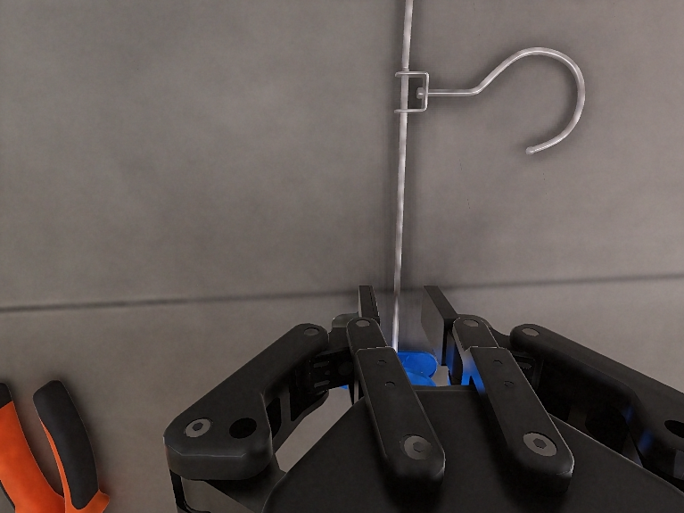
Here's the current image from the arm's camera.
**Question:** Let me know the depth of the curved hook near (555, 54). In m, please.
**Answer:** Looks like 0.141 m.

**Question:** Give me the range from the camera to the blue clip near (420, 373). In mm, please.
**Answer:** The depth is 166 mm.

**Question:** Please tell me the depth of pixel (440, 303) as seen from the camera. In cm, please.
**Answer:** The camera is 14.3 cm from pixel (440, 303).

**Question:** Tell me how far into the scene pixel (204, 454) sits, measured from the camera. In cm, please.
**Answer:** About 7.0 cm.

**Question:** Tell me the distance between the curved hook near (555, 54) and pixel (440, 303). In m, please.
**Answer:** Around 0.115 m, point to point.

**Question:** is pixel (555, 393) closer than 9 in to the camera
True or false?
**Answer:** true

